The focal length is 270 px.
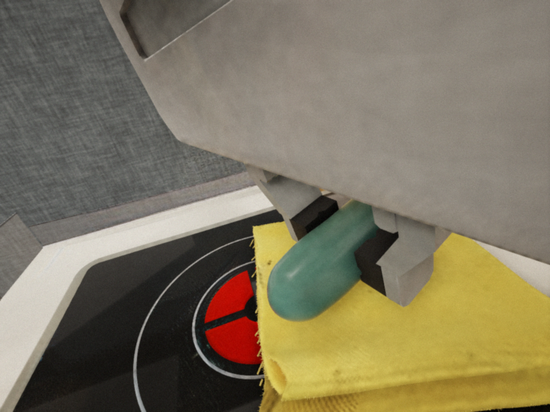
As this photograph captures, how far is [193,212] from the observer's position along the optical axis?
8.48 inches

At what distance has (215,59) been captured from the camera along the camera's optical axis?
0.060m

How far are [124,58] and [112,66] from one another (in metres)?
0.013

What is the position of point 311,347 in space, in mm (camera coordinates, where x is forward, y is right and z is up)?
(89, 12, -47)

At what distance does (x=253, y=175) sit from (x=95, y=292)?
0.377ft

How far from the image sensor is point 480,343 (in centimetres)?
8.2

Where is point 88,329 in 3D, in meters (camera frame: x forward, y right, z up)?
(0.125, -0.087, -0.058)

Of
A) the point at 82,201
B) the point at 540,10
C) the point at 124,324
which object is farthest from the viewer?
the point at 82,201

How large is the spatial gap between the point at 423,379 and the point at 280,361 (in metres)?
0.042

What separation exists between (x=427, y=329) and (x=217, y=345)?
0.250 ft

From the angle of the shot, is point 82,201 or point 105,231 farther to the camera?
point 82,201

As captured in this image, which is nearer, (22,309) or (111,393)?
(111,393)

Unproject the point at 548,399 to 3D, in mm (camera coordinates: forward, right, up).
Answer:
(70, 72, -51)

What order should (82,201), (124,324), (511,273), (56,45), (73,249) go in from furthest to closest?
(82,201) > (56,45) > (73,249) > (124,324) > (511,273)

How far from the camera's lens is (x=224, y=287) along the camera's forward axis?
0.132 meters

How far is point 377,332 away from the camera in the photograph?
9.0 centimetres

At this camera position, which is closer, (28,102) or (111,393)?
(111,393)

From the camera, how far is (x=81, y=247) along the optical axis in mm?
200

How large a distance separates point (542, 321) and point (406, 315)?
0.040 m

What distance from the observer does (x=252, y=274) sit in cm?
13.6

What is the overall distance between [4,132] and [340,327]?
318 millimetres

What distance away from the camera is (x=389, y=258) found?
0.222 feet

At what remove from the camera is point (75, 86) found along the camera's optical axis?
0.235m
